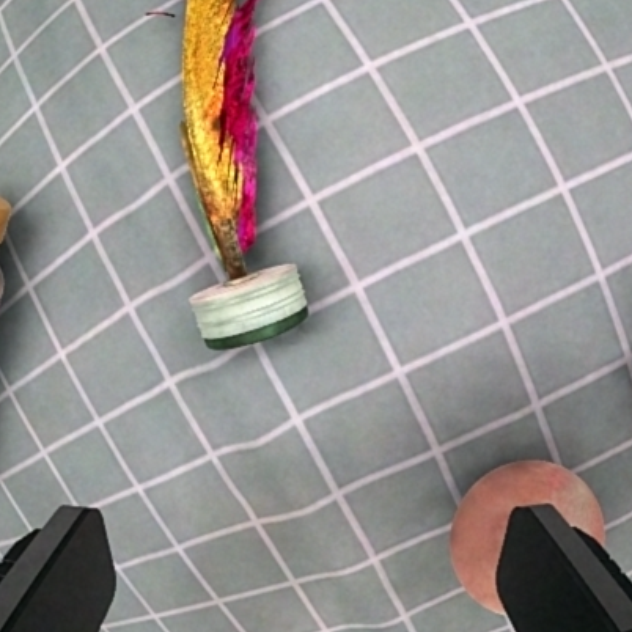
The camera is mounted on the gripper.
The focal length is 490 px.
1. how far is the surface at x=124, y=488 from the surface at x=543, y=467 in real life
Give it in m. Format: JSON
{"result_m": 0.192}
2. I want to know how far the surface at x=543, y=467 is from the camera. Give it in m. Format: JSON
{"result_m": 0.159}
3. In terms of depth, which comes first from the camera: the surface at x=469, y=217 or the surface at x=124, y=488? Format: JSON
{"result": "surface at x=469, y=217"}
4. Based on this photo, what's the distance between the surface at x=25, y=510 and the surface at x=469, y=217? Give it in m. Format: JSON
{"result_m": 0.278}
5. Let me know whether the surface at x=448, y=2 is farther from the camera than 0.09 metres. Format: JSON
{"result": true}
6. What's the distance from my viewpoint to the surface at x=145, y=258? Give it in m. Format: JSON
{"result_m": 0.199}
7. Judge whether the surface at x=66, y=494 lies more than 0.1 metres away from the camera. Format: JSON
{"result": true}
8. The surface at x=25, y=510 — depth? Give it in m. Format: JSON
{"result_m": 0.233}
